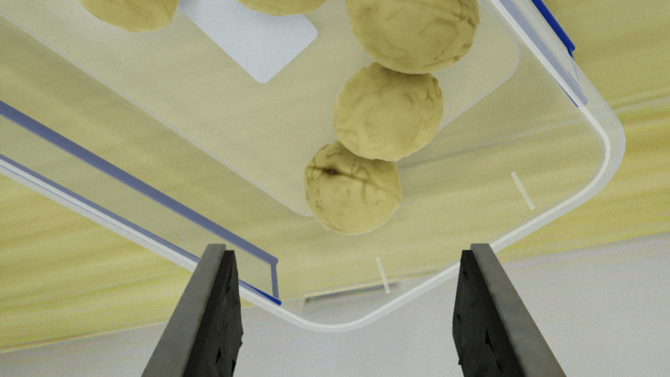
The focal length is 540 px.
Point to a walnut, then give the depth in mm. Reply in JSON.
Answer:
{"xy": [379, 99], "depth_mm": 177}

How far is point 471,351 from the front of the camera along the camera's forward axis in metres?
0.11

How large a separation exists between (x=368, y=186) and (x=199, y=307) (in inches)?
4.21

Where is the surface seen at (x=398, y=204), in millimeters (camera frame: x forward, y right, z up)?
(210, 25, -6)

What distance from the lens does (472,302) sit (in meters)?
0.11

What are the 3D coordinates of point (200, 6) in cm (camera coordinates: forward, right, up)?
(18.5, -4.6, 6.2)

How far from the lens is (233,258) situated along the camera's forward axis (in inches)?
4.58

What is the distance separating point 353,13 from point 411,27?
0.02 meters

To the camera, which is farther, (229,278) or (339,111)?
(339,111)

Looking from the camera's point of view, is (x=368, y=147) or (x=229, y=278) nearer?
(x=229, y=278)

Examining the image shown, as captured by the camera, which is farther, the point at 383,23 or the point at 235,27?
the point at 235,27

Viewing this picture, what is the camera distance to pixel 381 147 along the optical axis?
0.18 m

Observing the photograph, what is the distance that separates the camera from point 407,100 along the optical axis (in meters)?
0.18

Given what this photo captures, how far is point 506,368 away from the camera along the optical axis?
0.09 meters

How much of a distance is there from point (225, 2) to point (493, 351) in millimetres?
144

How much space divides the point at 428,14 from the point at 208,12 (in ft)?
0.26

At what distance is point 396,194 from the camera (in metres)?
0.21

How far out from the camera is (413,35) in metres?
0.16
